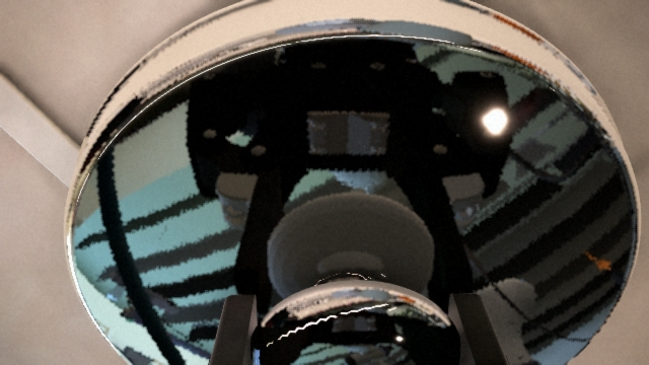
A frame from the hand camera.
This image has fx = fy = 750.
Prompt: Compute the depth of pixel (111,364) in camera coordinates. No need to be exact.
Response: 25 cm.

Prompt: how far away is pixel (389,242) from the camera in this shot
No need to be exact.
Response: 15 cm.

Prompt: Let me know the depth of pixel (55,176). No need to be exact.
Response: 20 cm.

